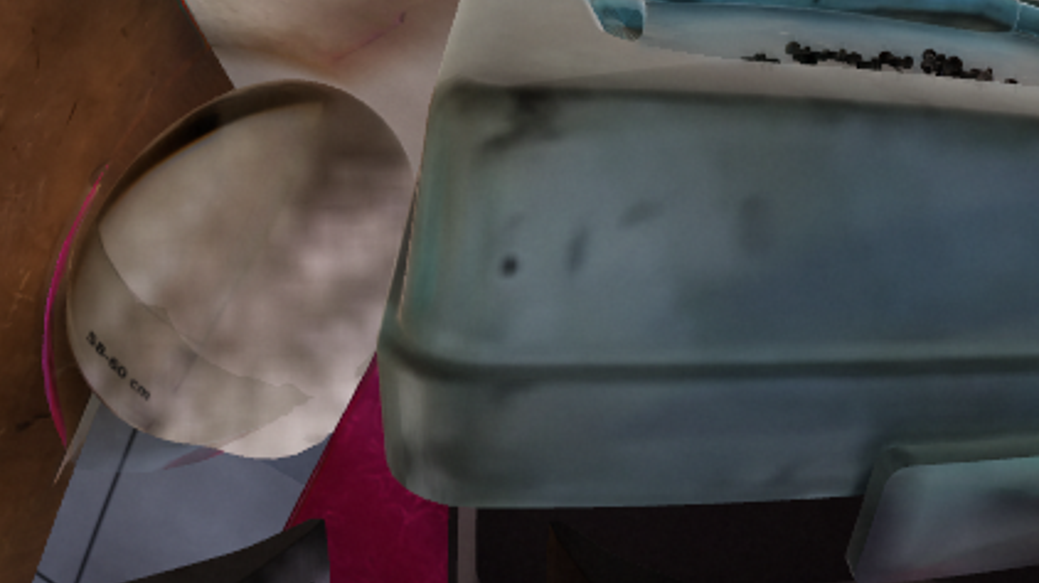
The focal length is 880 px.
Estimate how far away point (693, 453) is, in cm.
7.3
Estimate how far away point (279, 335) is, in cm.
45.8
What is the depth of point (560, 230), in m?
0.067
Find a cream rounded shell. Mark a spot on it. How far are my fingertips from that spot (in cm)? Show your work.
Where the fingertips would meet: pixel (437, 549), depth ~ 16.7 cm
Cream rounded shell: pixel (296, 234), depth ~ 45.7 cm
Ahead = object depth - fingertip depth = 45.7 - 16.7 = 29.0 cm
Right of the fingertips ~ -8.9 cm
Down from the fingertips ~ -7.6 cm
Straight-line distance = sqrt(ahead**2 + right**2 + down**2) = sqrt(29.0**2 + (-8.9)**2 + (-7.6)**2) = 31.3 cm
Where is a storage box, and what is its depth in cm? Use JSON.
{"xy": [882, 345], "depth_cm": 7.1}
